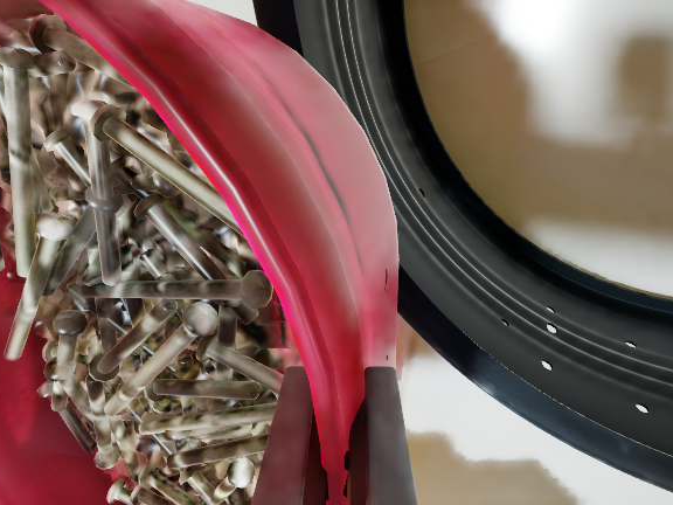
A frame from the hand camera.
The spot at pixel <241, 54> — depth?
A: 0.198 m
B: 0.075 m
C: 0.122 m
B
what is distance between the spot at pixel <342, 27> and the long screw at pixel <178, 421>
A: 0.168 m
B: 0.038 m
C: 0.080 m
A
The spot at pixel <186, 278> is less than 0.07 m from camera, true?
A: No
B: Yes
A
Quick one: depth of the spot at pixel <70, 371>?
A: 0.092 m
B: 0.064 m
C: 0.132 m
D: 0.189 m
C
